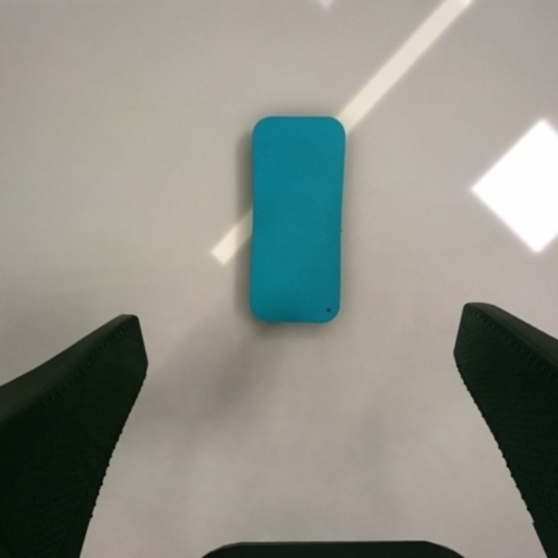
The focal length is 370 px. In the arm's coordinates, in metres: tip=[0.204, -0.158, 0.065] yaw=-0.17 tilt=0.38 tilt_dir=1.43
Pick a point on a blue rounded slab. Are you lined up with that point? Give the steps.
Blue rounded slab: at (283, 179)
Spot straight below the gripper: (294, 296)
Error right in the image ≈ -0.004 m
Error up in the image ≈ 0.062 m
Image right, in the arm's axes = (cos(yaw), sin(yaw)) = (cos(-0.17), sin(-0.17)) = (0.986, -0.169)
Image up, in the arm's axes = (-sin(yaw), cos(yaw)) = (0.169, 0.986)
Move = error right * image right + error up * image up = -0.004 * (0.986, -0.169) + 0.062 * (0.169, 0.986) = (0.007, 0.062) m
New position = tip + move = (0.204, -0.158) + (0.007, 0.062) = (0.211, -0.096) m
Length of the move = sqrt(0.007^2 + 0.062^2) = 0.062 m
Lined up (within 0.02 m)? 0.062 >= 0.02, so no
